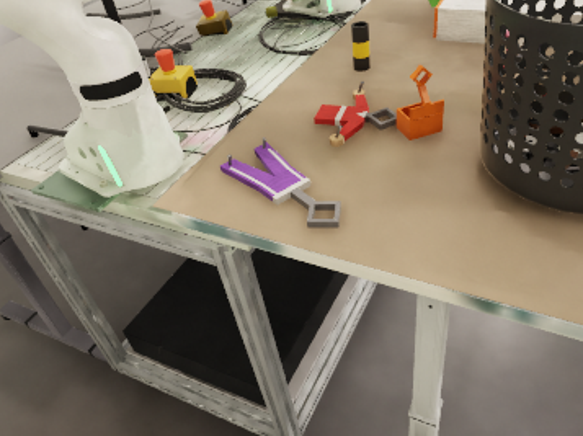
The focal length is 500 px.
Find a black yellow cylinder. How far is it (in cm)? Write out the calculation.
Pixel: (361, 26)
Edge pixels: (359, 21), (361, 71)
Size in the image = sqrt((361 - 359)**2 + (71 - 21)**2) = 50 px
True size ~ 7.4 cm
Depth = focal length * true size / size in the image = 500 * 7.4 / 50 = 74.0 cm
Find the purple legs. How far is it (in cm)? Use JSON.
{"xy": [283, 178], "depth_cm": 56.9}
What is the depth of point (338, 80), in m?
0.77
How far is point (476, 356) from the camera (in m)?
1.38
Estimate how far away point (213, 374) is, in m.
1.19
